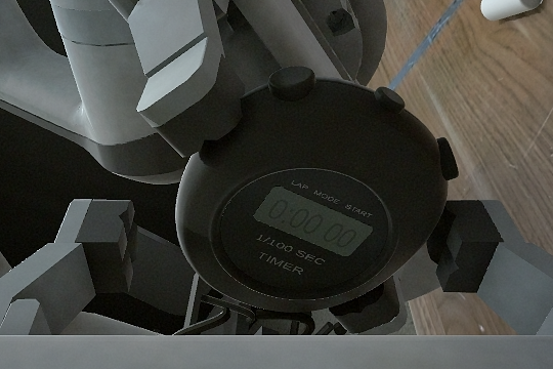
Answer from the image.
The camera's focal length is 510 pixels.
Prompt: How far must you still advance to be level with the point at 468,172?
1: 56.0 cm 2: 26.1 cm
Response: 2

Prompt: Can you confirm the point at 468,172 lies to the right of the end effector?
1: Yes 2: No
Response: 1

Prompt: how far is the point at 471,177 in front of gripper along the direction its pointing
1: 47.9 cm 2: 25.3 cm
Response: 2

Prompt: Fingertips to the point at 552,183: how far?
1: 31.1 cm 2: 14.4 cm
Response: 1

